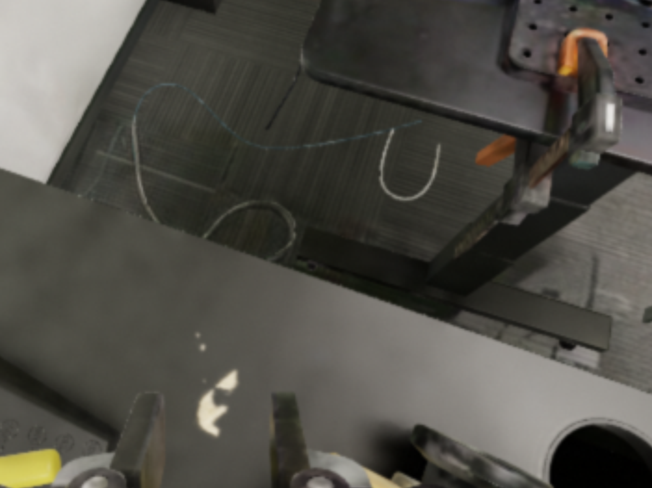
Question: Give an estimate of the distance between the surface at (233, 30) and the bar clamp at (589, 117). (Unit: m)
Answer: Straight line: 1.140m.

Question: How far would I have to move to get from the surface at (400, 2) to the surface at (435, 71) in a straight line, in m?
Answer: roughly 0.069m

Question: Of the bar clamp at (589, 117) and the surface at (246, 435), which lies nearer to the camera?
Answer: The surface at (246, 435) sits closer.

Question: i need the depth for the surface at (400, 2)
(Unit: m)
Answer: Somewhere near 0.432m.

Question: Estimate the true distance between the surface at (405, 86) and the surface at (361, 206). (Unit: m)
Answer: 0.796m

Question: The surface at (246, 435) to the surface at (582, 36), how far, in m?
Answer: I'd say 0.359m.

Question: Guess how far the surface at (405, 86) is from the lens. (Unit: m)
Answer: About 0.405m from the camera.

